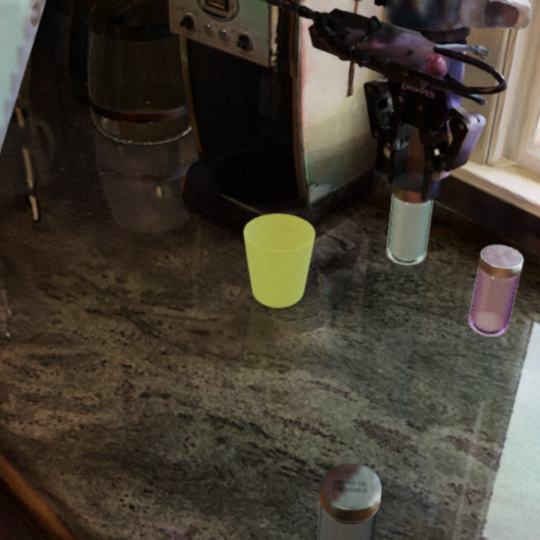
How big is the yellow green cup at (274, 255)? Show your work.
Actual span ≈ 10.2 cm
Edge pixels: (266, 305), (282, 214)
Apparent span = √((282 - 266)² + (305 - 214)²) = 92 px
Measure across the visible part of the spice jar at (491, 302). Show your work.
Actual span ≈ 4.2 cm
Edge pixels: (472, 299), (512, 307)
Apparent span = √((512 - 472)² + (307 - 299)²) = 41 px
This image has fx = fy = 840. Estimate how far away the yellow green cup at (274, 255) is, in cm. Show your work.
Depth = focal length · actual span / apparent span = 840 · 10.2 / 92 = 93.1 cm
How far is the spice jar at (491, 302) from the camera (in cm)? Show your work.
Depth = focal length · actual span / apparent span = 840 · 4.2 / 41 = 86.0 cm
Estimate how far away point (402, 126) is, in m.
0.844
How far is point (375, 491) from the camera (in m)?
0.601
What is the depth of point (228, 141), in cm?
114.8
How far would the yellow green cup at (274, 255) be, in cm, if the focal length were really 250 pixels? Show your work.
Depth = focal length · actual span / apparent span = 250 · 10.2 / 92 = 27.7 cm
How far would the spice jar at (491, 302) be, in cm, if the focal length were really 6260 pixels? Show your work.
Depth = focal length · actual span / apparent span = 6260 · 4.2 / 41 = 641.3 cm
